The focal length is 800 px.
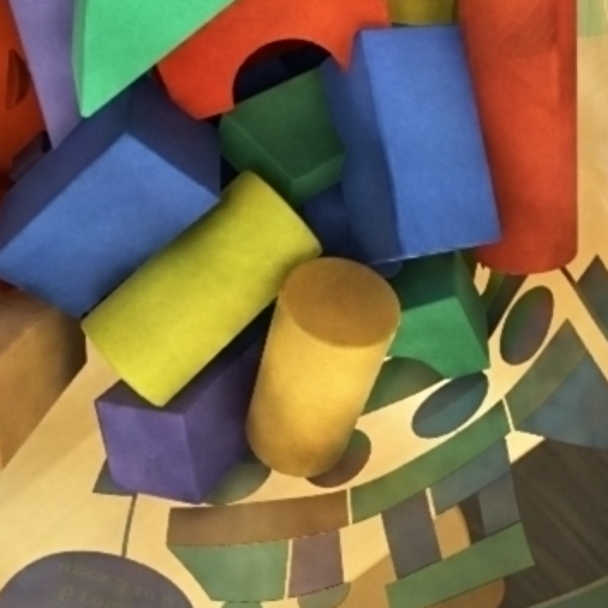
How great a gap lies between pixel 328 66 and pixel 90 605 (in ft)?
0.597

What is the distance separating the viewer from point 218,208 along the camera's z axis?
25.5cm

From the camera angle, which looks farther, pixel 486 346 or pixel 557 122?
pixel 486 346

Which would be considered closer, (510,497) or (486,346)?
(510,497)

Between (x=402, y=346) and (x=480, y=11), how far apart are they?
12.3 cm

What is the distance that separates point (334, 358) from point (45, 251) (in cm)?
9.8

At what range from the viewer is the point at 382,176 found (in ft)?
0.807

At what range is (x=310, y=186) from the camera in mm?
266

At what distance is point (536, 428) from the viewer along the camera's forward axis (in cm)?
26.0

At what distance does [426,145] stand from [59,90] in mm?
119

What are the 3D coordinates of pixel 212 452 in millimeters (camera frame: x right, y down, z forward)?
(-32, 50, 284)

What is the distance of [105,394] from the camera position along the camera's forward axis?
284mm

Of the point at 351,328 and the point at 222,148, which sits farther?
the point at 222,148

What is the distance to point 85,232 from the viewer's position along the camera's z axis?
251mm

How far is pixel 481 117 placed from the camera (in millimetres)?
257

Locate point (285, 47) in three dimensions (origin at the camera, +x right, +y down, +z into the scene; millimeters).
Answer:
(-7, -101, 304)

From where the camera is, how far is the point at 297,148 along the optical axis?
263 mm
